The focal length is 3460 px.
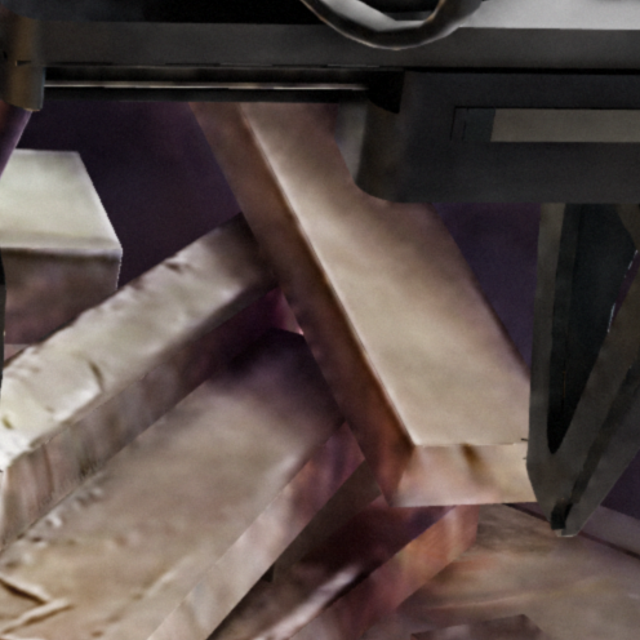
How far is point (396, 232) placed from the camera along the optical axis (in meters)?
1.005

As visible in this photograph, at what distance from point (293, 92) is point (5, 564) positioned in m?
0.434

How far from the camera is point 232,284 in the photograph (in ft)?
3.264

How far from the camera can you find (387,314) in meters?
0.965

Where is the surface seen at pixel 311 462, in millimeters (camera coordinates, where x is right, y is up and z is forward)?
(-2, -39, 939)

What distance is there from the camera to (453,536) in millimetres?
1001

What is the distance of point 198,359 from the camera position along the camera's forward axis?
38.11 inches

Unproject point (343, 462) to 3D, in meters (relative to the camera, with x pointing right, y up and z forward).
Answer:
(0.007, -0.040, 0.962)

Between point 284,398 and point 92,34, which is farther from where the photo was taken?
point 284,398

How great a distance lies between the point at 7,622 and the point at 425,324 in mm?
166

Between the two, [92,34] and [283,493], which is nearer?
[92,34]

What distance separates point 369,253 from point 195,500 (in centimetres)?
10.8

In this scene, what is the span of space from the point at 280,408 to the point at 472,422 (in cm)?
6.1

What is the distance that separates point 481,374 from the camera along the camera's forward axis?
955 mm

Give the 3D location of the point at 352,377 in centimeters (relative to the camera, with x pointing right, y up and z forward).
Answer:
(0.9, -1.6, 95.1)

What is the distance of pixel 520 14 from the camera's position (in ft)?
1.509

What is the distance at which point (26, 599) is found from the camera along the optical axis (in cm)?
87.5

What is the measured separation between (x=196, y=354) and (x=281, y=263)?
4.9 cm

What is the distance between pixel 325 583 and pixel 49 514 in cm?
8.1

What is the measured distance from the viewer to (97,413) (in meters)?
0.920
